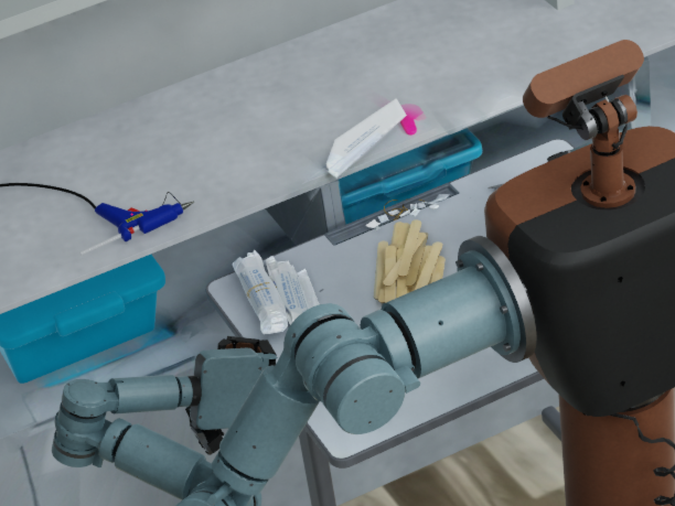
Say the depth of point (434, 344). Answer in m. Leave out the unit. 2.45
Say the depth of the blue hot glue gun at (115, 217). Answer in m. Leave out the unit. 3.31
Say the depth of point (588, 260). Answer in m. Leave out the unit. 2.43
Say the depth of the white wrapped stick packet at (274, 310). Answer in m. Leave out the unit. 3.21
Say the depth of point (509, 356). Answer in m. Leave out the unit. 2.55
Say the depth of point (587, 127). Answer in m. Leave out the unit. 2.43
